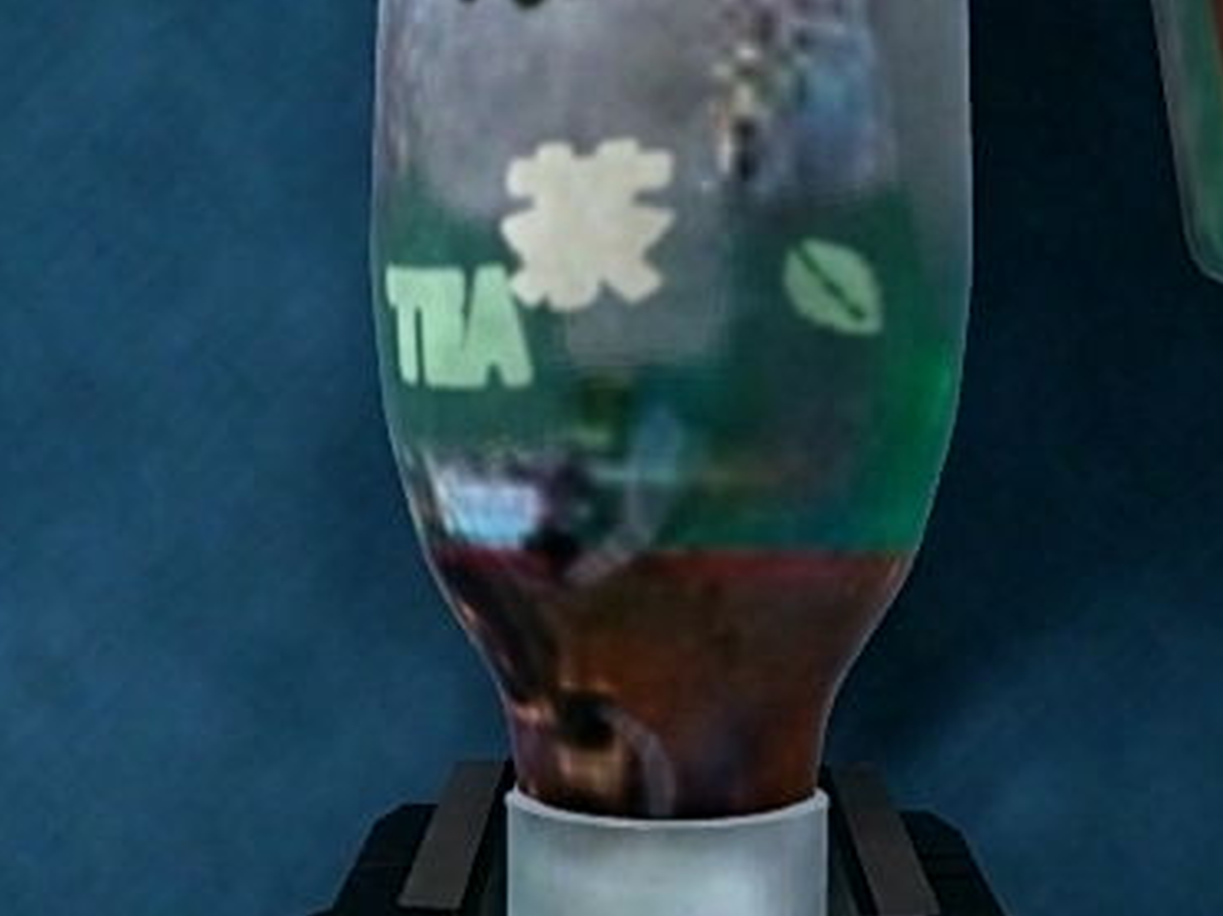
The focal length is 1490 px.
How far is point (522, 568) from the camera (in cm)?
12.3
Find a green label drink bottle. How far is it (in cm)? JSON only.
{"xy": [555, 163], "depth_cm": 11.7}
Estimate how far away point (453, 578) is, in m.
0.131
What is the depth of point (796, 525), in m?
0.120
